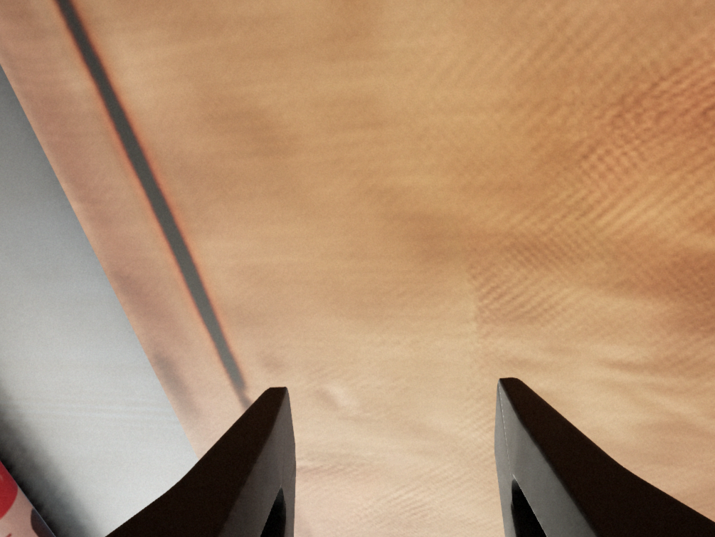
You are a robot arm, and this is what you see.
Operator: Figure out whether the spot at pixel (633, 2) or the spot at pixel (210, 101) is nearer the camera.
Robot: The spot at pixel (633, 2) is closest.
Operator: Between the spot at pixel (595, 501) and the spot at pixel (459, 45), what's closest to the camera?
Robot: The spot at pixel (595, 501) is the nearer one.
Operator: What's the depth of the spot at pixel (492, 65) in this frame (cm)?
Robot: It's 12.2 centimetres away.
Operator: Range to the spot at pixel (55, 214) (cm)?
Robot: Depth: 20.4 centimetres.
